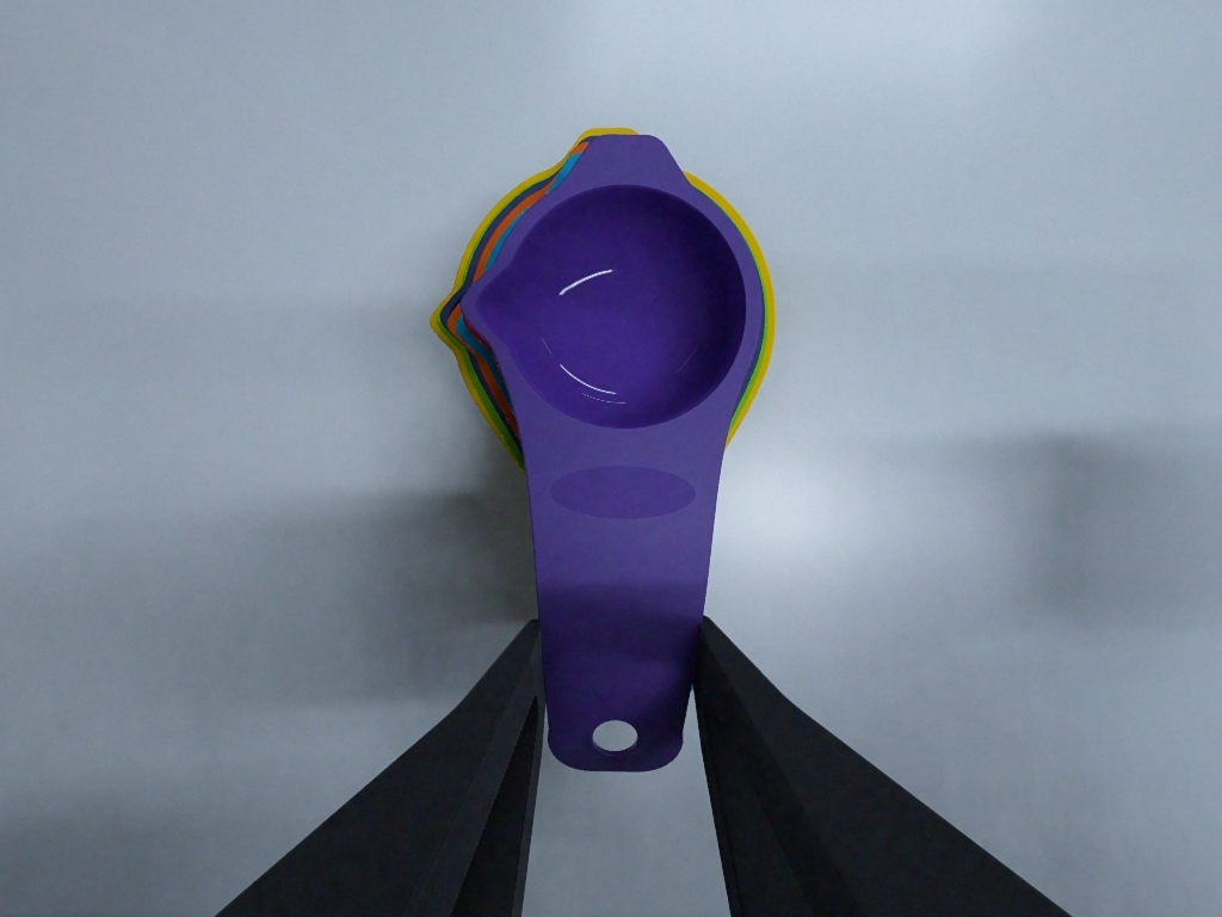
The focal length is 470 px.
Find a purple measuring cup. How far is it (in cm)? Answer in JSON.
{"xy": [621, 419], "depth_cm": 10.6}
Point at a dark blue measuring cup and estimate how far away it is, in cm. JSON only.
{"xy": [493, 225], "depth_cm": 11.6}
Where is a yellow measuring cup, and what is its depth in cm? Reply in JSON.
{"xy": [434, 327], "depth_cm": 12.0}
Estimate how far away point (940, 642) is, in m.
0.182
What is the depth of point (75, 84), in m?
0.168
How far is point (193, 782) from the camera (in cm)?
17.0
